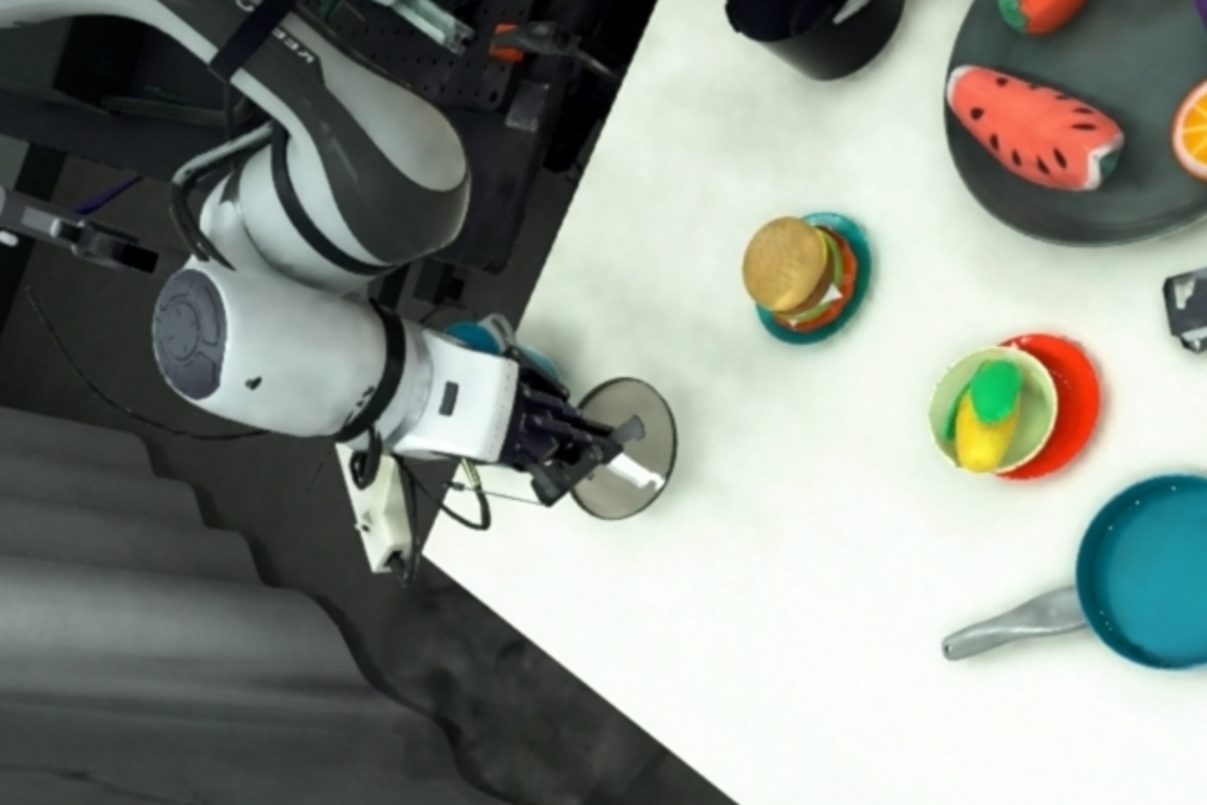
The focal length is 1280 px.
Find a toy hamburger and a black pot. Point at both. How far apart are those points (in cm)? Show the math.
Toy hamburger: at (789, 259), depth ≈ 88.9 cm
Black pot: at (829, 27), depth ≈ 89.8 cm
Gap in the image plane ≈ 16.6 cm
Depth gap = 89.8 - 88.9 = 0.9 cm
Distance = √(gap in the image plane² + depth gap²) = √(16.6² + 0.9²) = 16.6 cm
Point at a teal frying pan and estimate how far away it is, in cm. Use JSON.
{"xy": [1197, 542], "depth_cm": 74.9}
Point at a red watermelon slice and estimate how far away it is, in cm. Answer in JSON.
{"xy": [1047, 121], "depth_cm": 79.1}
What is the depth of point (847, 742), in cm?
87.5
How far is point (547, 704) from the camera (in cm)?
211.0
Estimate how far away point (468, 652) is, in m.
2.250
